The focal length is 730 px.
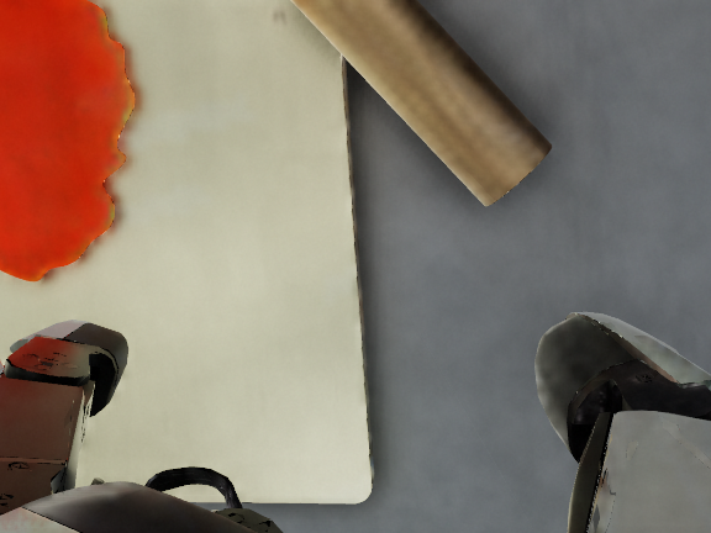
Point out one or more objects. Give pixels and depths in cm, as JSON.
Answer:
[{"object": "wooden rolling pin", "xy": [494, 127], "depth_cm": 20.0}]

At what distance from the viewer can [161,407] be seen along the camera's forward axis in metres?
0.263

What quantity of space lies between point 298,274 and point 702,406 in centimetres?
14.4

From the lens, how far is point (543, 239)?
9.38 inches

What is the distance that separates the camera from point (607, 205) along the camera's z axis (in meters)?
0.233

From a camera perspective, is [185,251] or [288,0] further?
[185,251]

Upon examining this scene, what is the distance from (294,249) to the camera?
0.243 meters

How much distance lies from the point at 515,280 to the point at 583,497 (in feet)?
0.450

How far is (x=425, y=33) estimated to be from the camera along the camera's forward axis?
19.9cm

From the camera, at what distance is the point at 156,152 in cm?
24.3

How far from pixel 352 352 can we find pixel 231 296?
4.6cm

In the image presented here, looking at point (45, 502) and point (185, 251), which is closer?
point (45, 502)

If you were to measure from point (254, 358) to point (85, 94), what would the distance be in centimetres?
10.5

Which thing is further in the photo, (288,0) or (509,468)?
(509,468)

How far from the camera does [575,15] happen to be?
22.3cm

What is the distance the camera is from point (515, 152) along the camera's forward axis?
20.0 centimetres

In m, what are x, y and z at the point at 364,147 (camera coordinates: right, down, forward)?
(0.003, -0.040, 0.241)

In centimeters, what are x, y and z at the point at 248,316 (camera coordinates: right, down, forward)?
(-3.7, 1.7, 25.1)
